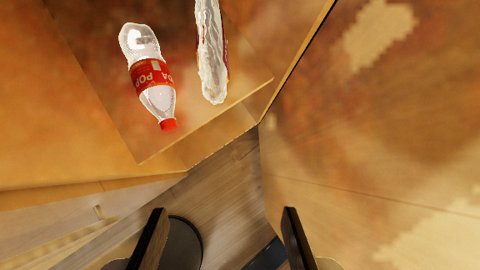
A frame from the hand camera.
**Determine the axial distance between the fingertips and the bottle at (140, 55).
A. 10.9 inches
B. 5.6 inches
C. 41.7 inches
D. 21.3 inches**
A

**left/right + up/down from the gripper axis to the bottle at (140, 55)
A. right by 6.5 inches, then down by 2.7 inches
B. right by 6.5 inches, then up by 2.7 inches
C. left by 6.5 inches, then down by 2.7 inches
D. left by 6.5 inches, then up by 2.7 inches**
D

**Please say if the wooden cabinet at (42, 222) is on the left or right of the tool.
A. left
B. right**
A

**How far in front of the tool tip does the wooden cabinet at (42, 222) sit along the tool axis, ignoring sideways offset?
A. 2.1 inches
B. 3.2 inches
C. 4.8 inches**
A

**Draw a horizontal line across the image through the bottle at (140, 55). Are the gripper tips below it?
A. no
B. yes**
B

